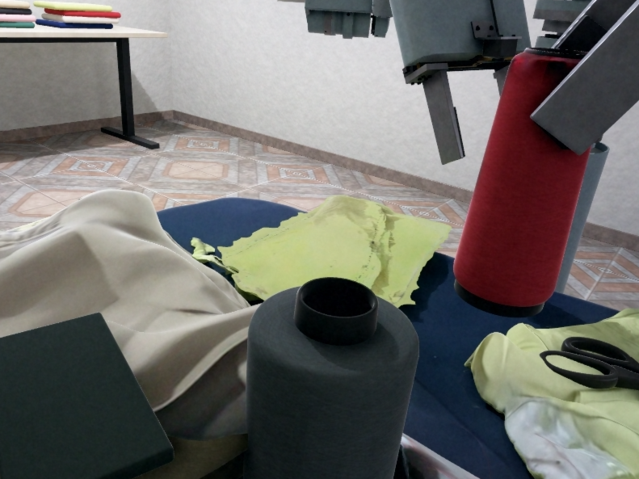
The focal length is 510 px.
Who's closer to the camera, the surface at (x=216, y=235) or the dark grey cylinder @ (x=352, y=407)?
the dark grey cylinder @ (x=352, y=407)
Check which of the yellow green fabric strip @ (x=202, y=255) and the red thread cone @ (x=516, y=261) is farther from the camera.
the yellow green fabric strip
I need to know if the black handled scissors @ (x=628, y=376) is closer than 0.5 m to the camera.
yep
